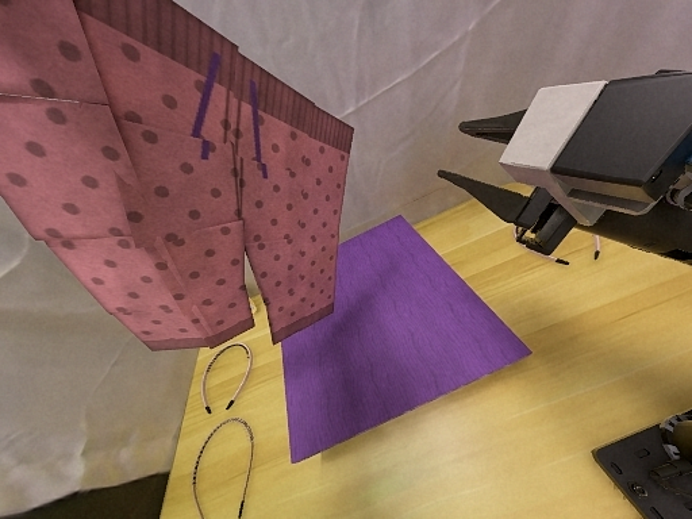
The purple rectangular mat located at (433, 350) has a depth from the camera of 31.2 centimetres.
Relative to the camera, point (675, 210) sits at a depth of 10.7 centimetres.
Point (45, 135) appears at a camera distance of 12.1 centimetres.
From the camera, point (7, 488) is more distant than point (173, 34) by 11.9 centimetres.
The distance from the camera to point (599, 131) comes out to 6.8 centimetres.
Between point (73, 27) and point (202, 126), the one lying at greater depth is point (202, 126).
A string stretched from the purple rectangular mat located at (433, 350) to point (173, 34) would measure 41.6 centimetres.
